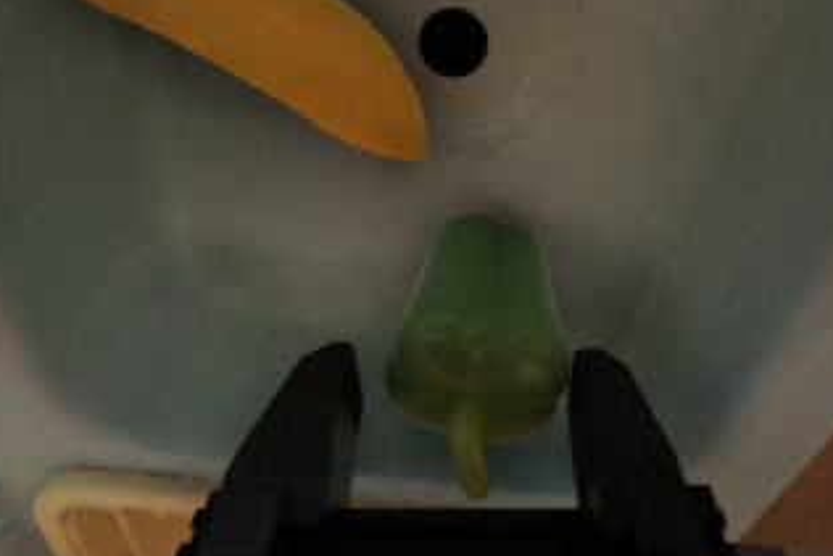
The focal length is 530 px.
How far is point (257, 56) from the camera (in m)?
0.109
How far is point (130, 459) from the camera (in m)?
0.142
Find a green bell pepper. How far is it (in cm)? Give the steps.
Position in the image: (496, 383)
Opposite edges: (398, 323), (565, 389)
Size in the image = √((565 - 398)² + (389 - 323)²) = 180 px
True size ≈ 4.2 cm
Distance = focal length · true size / size in the image = 530 · 4.2 / 180 = 12.4 cm
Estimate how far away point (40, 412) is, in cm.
13.0
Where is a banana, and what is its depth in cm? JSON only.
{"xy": [220, 19], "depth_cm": 10.5}
